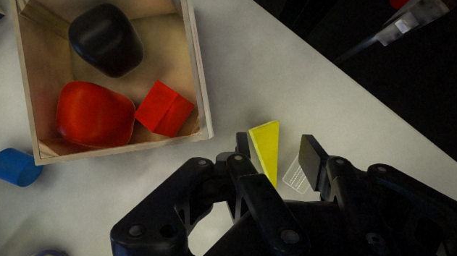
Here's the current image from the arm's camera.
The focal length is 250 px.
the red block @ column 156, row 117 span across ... 42 millimeters
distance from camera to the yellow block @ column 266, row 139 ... 217 millimeters
